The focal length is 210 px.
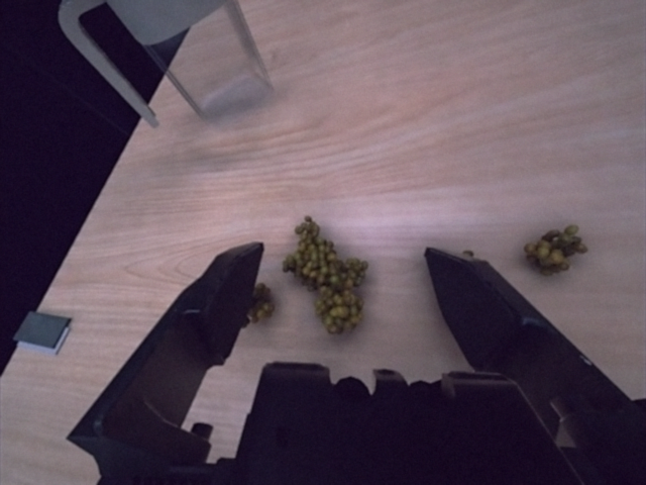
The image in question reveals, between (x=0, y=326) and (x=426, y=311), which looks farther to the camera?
(x=0, y=326)

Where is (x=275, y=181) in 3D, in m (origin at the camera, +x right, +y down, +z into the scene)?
(-0.036, -0.046, 0.159)

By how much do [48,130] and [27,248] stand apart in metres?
0.469

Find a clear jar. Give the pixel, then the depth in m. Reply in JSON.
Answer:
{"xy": [232, 82], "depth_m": 0.167}

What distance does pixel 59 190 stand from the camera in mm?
876

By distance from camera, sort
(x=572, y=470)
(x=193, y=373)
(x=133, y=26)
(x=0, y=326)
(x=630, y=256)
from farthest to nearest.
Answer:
(x=0, y=326), (x=133, y=26), (x=630, y=256), (x=193, y=373), (x=572, y=470)

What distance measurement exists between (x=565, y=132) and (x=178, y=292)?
0.839 feet

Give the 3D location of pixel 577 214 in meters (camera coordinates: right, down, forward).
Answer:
(0.126, -0.014, 0.105)

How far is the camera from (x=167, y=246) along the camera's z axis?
6.15 inches

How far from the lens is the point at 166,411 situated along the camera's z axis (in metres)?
0.053

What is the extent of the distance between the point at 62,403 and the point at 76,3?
23.3 centimetres

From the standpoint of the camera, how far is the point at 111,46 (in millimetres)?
994

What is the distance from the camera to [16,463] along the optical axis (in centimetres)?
11.6

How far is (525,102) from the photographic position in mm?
138

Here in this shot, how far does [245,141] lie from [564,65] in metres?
0.237

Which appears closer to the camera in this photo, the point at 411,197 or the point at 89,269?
the point at 411,197

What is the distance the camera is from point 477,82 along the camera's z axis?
15.4 cm

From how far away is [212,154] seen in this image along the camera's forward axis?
18.8 centimetres
